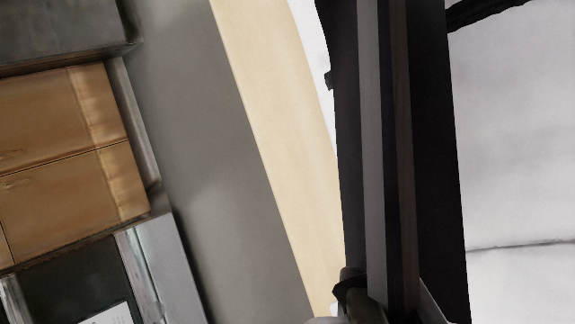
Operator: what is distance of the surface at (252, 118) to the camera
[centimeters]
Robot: It's roughly 47.7 cm from the lens.
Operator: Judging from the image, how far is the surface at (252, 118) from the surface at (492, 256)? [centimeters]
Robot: Best guess: 22.4 cm.
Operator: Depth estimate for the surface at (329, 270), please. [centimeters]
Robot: Maybe 46.4 cm.
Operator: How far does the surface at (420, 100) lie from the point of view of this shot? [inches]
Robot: 8.3 in.
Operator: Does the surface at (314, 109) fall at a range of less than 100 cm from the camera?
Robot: Yes
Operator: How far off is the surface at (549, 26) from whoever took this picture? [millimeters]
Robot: I'd say 267 mm.
